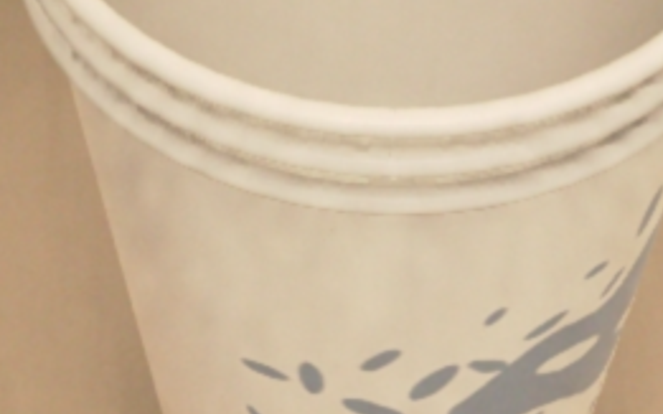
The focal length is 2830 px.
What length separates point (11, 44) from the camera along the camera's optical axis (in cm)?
37.9

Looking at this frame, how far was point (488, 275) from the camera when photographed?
0.271 metres

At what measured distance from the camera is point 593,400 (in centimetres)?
32.2

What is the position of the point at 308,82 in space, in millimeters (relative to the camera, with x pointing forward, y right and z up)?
(338, -3, 15)

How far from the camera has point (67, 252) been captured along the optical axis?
14.11 inches

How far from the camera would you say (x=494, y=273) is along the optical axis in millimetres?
271

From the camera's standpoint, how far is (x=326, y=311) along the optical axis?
0.276 meters

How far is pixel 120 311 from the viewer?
353mm

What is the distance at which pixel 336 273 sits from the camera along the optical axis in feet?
0.883

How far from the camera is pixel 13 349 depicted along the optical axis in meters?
0.349

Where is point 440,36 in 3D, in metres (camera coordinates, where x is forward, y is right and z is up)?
(0.333, 0.013, 0.020)
